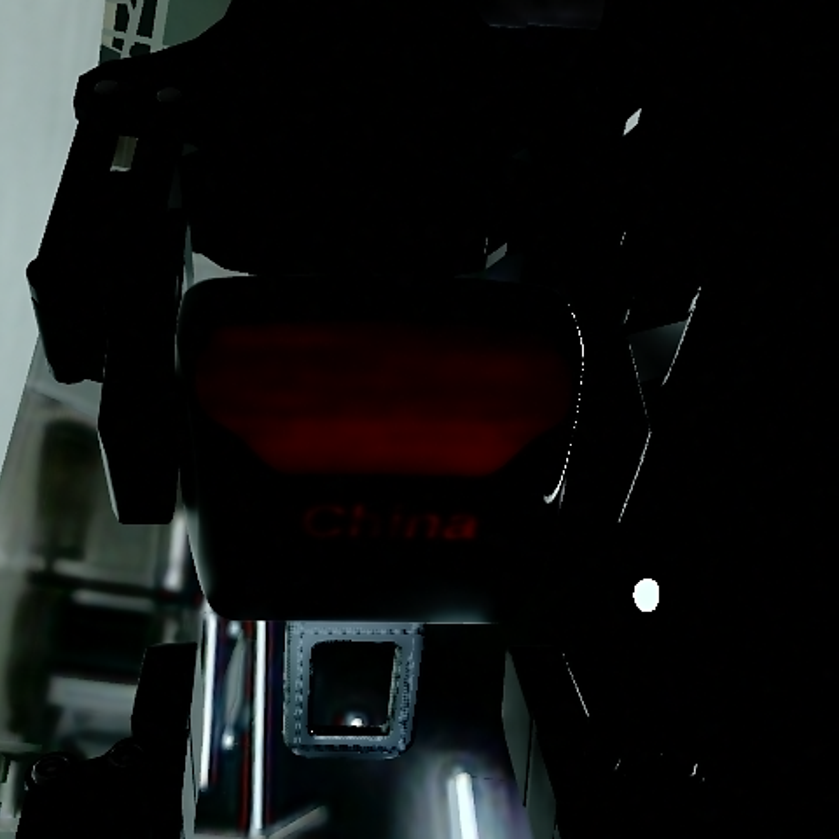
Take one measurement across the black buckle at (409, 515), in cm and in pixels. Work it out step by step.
Real size: about 4.6 cm
Edge pixels: (185, 515), (559, 515)
Size in the image = 559 - 185 = 374 px
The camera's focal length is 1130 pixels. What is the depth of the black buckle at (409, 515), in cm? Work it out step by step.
Depth = focal length * real size / size in the image = 1130 * 4.6 / 374 = 13.9 cm
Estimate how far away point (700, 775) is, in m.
0.151
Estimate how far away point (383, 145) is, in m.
0.171
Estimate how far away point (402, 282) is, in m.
0.146
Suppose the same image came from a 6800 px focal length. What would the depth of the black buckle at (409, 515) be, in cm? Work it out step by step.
Depth = focal length * real size / size in the image = 6800 * 4.6 / 374 = 83.6 cm
